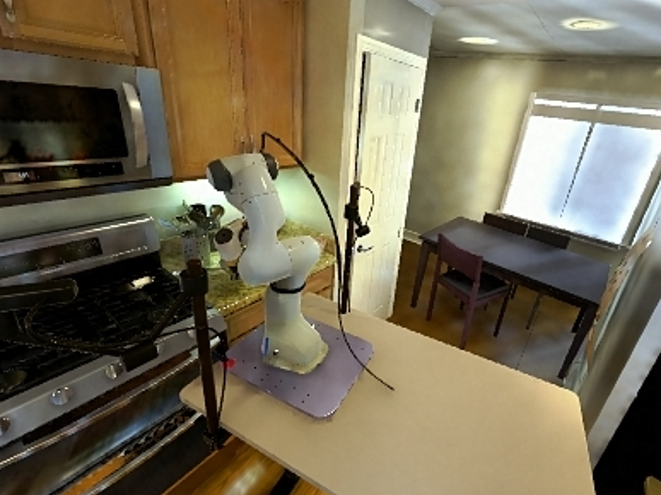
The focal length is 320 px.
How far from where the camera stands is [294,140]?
6.033ft

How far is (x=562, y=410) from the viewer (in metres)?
0.907

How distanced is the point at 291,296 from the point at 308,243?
0.554 feet

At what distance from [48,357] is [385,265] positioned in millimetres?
1852

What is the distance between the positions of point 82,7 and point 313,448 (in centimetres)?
148.3

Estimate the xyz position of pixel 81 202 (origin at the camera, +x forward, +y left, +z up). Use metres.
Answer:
(1.582, 1.032, 0.217)

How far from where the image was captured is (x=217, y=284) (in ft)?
5.479

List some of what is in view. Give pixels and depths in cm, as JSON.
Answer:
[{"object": "oven door", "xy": [149, 400], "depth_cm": 132.6}, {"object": "microwave door", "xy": [12, 132], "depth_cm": 105.1}]

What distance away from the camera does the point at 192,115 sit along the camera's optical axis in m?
1.430

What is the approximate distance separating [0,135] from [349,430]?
1264 millimetres

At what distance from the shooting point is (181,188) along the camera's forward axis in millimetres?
1851

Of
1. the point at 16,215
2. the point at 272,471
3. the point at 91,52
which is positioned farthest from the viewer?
the point at 272,471

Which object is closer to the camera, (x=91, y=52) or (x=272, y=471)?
(x=91, y=52)

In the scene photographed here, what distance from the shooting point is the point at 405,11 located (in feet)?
5.516

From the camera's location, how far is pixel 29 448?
41.69 inches

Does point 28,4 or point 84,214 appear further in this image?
point 84,214

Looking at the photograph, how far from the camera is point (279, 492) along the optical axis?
1.621 meters

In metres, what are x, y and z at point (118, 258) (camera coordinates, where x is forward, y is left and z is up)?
(1.602, 0.887, -0.030)
